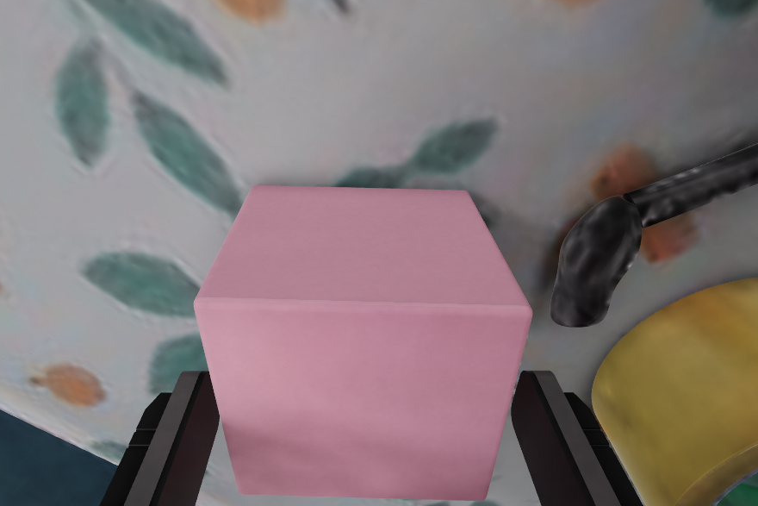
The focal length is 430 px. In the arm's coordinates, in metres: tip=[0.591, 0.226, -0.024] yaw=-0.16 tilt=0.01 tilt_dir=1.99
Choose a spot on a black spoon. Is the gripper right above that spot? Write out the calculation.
Black spoon: pixel (615, 227)
Going straight down, the gripper lands at: (363, 293)
Offset right in the picture: about 0.073 m
Offset up in the picture: about 0.039 m
Picture right, in the arm's axes = (cos(yaw), sin(yaw)) = (cos(-0.16), sin(-0.16)) = (0.987, -0.159)
Picture up, in the arm's axes = (-sin(yaw), cos(yaw)) = (0.159, 0.987)
Move = offset right * picture right + offset up * picture up = 0.073 * (0.987, -0.159) + 0.039 * (0.159, 0.987) = (0.078, 0.027) m
New position = tip + move = (0.591, 0.226) + (0.078, 0.027) = (0.669, 0.253) m
Length of the move = sqrt(0.078^2 + 0.027^2) = 0.083 m
Lined up (within 0.02 m)? 0.083 >= 0.02, so no
